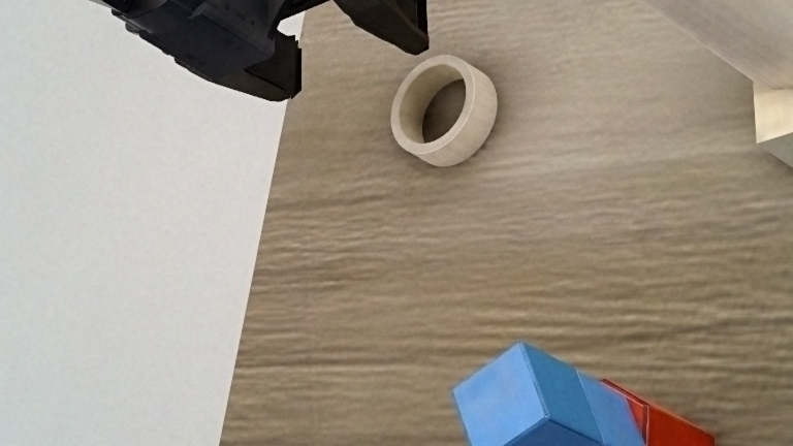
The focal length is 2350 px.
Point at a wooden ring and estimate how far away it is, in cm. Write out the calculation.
Position in the image: (467, 142)
Opposite edges: (417, 156), (470, 65)
Apparent size = sqrt((470 - 417)^2 + (156 - 65)^2) = 105 px
True size: about 4.0 cm
Depth = focal length * true size / apparent size = 2350 * 4.0 / 105 = 89.5 cm
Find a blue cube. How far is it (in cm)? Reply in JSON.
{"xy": [617, 413], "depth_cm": 75.0}
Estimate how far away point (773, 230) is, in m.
0.801
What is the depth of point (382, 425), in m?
0.884
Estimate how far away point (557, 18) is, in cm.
89.7
